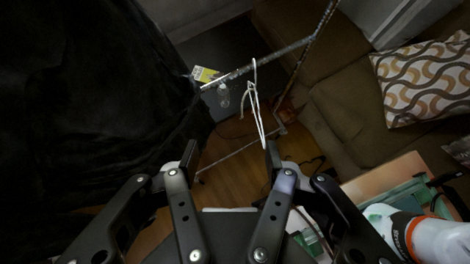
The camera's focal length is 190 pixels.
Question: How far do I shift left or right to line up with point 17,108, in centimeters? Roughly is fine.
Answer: 21 centimeters left

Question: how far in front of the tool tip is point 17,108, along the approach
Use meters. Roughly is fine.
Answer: 0.03 meters

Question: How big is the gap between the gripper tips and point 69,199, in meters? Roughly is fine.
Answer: 0.33 meters

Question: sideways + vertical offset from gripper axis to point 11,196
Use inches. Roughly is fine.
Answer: 10 inches left and 3 inches down

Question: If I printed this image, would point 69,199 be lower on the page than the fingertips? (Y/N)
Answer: Y

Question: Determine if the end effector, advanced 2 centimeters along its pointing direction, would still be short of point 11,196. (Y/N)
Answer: N

